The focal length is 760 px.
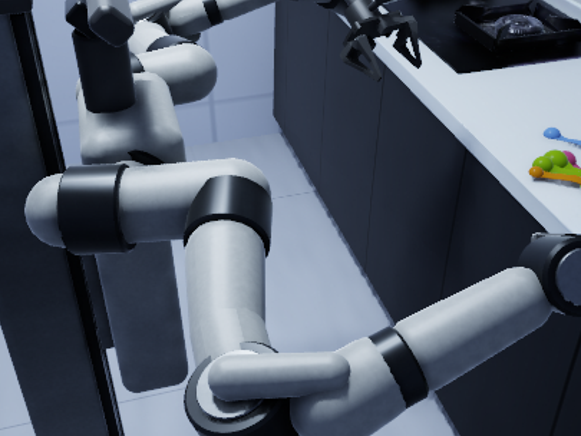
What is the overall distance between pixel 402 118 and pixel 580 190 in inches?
23.23

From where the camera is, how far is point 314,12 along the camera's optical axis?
2.331 metres

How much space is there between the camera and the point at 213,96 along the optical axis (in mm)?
2926

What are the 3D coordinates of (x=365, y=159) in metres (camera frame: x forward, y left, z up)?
(2.061, -0.204, 0.159)

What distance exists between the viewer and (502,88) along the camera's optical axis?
1.600 meters

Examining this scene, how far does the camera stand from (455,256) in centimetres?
159.5

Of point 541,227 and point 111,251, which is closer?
point 111,251

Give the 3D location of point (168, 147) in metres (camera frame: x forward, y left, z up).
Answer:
(0.850, 0.136, 0.080)

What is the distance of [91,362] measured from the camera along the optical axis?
1.058 metres

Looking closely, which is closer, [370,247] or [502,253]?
[502,253]

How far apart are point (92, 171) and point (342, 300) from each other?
1.508 meters

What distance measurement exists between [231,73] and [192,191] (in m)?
2.187

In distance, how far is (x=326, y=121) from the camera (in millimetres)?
2358

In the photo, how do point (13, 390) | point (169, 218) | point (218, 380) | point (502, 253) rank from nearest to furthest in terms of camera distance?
point (218, 380) < point (169, 218) < point (502, 253) < point (13, 390)

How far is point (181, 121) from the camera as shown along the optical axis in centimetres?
294.7

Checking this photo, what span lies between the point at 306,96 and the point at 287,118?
287mm

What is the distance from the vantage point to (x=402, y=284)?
1.918 metres
